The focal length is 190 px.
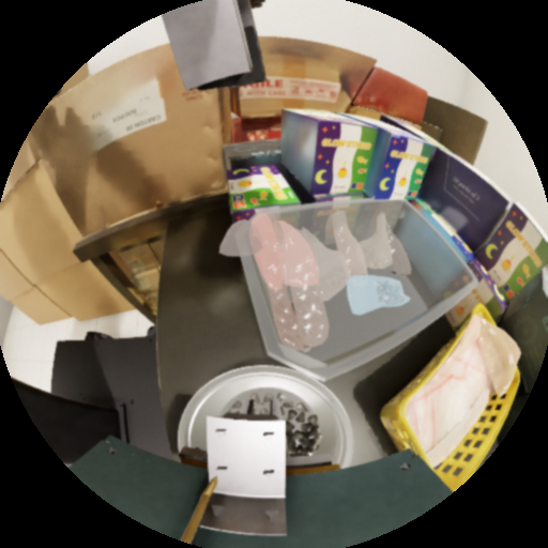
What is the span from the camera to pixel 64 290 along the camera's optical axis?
19.91 inches

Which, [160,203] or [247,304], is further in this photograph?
[160,203]

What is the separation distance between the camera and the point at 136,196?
12.52 inches

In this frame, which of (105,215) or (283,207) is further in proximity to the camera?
(105,215)

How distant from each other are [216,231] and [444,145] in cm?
78.0

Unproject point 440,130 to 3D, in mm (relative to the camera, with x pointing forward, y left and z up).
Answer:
(352, -562, 486)

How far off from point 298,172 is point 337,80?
293mm

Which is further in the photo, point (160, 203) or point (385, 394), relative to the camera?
point (160, 203)

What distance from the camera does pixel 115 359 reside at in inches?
14.72

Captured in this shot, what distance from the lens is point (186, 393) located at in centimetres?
16.1

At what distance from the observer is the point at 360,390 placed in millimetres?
163

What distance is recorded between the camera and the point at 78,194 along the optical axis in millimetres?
244

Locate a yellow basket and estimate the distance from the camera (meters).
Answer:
(413, 444), 0.072 meters

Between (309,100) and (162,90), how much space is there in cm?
28.6

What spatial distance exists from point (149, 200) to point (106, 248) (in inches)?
5.87

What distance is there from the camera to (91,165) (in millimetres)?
220

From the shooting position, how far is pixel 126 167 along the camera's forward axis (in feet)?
0.866

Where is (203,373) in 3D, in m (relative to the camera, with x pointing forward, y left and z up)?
(0.176, 0.073, -0.103)
